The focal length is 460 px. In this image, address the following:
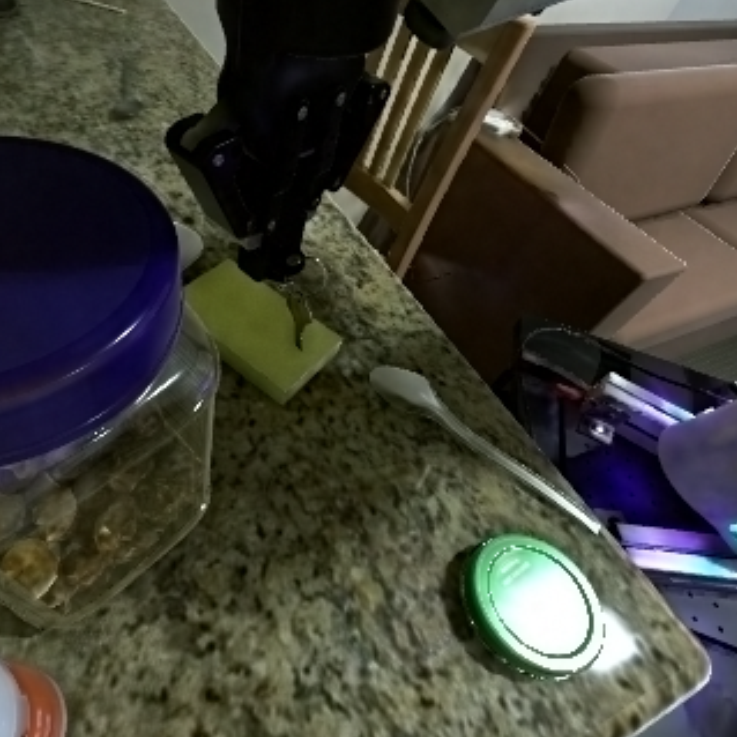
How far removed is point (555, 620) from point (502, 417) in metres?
0.137

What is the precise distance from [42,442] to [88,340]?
2.8cm

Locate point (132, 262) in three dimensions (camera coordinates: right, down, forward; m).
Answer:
(-0.066, -0.028, 0.110)

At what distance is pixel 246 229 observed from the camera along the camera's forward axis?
0.230m

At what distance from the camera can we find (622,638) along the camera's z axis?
0.287m

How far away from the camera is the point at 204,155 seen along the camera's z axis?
17.9cm

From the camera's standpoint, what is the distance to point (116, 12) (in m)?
0.642

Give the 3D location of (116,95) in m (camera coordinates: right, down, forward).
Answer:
(-0.315, -0.321, 0.496)

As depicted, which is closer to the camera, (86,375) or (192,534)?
(86,375)

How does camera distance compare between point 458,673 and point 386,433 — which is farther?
point 386,433

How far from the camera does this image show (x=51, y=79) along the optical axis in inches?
18.90

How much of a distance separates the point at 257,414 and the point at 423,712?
7.16 inches

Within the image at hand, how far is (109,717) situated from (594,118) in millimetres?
1495

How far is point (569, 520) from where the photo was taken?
0.325m

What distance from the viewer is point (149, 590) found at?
20.5 cm

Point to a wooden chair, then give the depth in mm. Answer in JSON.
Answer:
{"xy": [511, 38], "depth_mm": 781}

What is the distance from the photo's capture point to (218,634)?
0.677 ft
